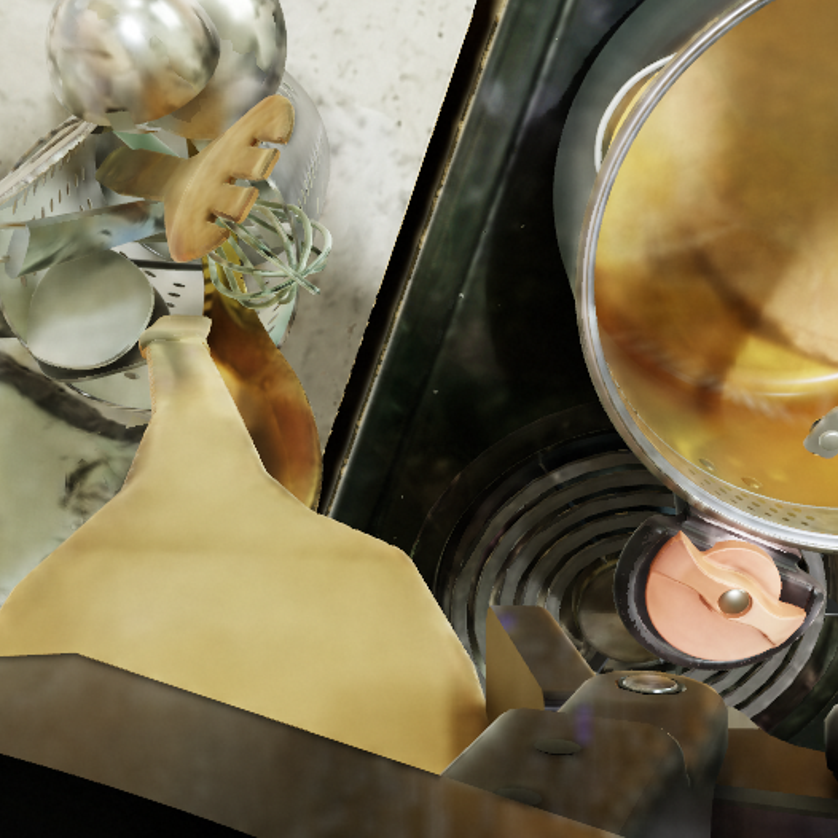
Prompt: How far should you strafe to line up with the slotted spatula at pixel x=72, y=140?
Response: 6.8 cm to the left

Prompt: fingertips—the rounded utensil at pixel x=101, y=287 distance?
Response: 37.4 cm

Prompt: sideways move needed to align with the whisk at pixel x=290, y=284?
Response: 0.5 cm to the right

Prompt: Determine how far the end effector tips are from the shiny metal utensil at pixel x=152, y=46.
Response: 29.9 cm

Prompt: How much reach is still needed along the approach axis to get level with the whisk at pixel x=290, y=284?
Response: 29.8 cm

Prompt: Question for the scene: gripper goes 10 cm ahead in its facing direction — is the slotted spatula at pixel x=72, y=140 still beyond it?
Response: yes

